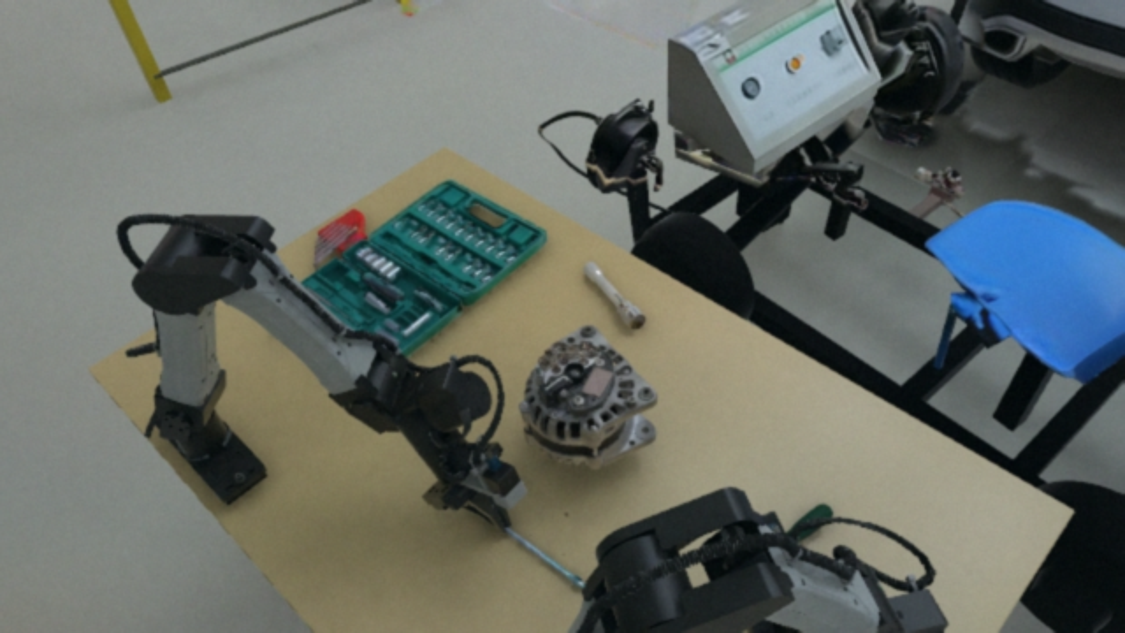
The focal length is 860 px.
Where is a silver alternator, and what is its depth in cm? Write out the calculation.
Location: (593, 428)
Edges: (537, 361), (627, 454)
Apparent size = √((627 − 537)² + (454 − 361)²) = 129 px
True size ≈ 16.9 cm
Depth = focal length × true size ÷ apparent size = 860 × 16.9 ÷ 129 = 112.7 cm
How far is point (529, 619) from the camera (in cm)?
101.1
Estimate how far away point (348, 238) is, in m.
1.471
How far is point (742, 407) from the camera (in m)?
1.199
